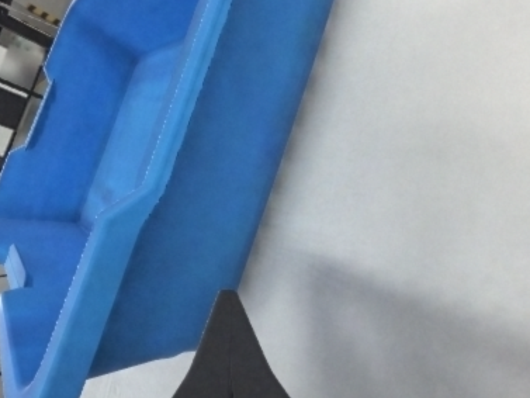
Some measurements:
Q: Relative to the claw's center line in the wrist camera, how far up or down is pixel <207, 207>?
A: Up: 0.5 cm
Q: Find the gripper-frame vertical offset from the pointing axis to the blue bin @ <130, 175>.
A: Down: 7.0 cm
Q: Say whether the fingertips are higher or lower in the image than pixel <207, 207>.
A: Lower
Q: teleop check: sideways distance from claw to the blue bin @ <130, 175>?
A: Left: 7.9 cm
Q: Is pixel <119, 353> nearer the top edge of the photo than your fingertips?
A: No
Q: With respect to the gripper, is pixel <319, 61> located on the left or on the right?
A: Right
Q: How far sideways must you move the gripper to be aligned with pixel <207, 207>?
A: Left: 0.7 cm
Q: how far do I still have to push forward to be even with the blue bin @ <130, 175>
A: 19.4 cm
